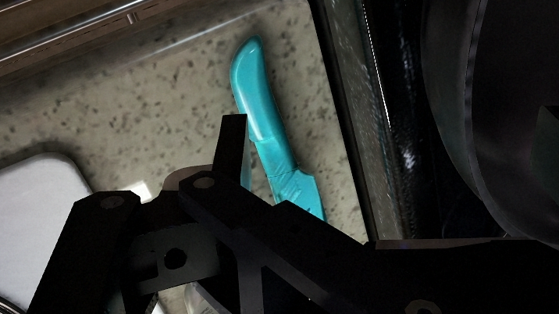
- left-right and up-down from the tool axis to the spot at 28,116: Left: 16.1 cm, down: 3.8 cm.
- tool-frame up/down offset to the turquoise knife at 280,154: Down: 8.1 cm.
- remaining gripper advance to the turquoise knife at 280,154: 13.2 cm.
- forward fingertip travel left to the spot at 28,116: 9.3 cm.
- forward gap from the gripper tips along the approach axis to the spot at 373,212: 15.4 cm.
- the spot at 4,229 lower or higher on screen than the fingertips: Lower.
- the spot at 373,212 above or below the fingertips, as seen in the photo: Below.
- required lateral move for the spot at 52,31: Left.
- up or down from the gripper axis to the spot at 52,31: Down.
